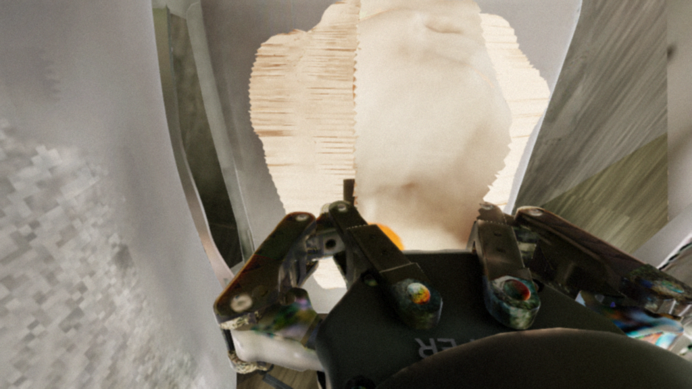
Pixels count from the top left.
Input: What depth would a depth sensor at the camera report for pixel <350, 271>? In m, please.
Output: 0.107m
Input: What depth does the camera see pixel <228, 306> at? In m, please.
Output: 0.075m
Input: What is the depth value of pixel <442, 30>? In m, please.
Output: 0.108m
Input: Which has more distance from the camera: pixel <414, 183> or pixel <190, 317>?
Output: pixel <190, 317>
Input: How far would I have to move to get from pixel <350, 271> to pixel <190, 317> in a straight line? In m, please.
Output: 0.209m
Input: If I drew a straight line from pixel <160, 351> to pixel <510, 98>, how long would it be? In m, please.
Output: 0.296m
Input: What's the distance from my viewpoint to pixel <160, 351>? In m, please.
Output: 0.186m
